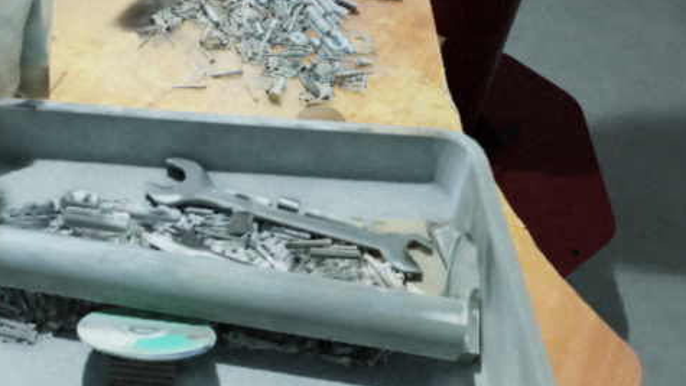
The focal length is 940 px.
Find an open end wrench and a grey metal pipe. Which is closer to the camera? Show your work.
Open end wrench: pixel (179, 194), depth: about 70.1 cm
Grey metal pipe: pixel (81, 279), depth: about 60.2 cm
Depths: 60.2 < 70.1
Answer: grey metal pipe
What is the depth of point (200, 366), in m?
0.613
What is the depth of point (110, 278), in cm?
60.1
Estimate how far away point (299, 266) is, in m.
0.675
